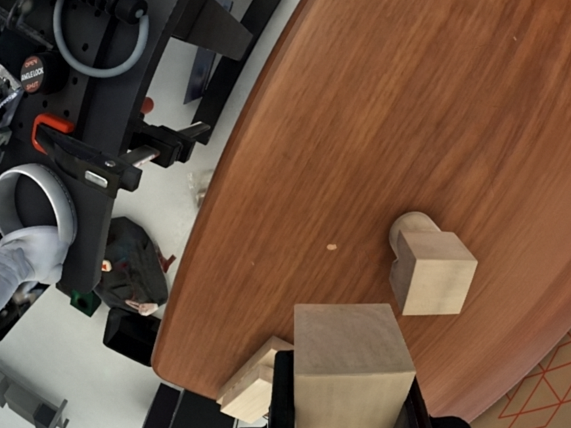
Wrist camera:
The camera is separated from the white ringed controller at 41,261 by 21 centimetres.
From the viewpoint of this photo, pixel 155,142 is 25 centimetres away.
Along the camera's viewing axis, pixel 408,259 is 13 centimetres out.
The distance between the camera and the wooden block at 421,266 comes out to 12 centimetres.
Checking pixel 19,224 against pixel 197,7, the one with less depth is pixel 19,224.
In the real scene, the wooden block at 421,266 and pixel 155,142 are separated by 23 centimetres, point to point.
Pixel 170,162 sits 26 centimetres from the camera.
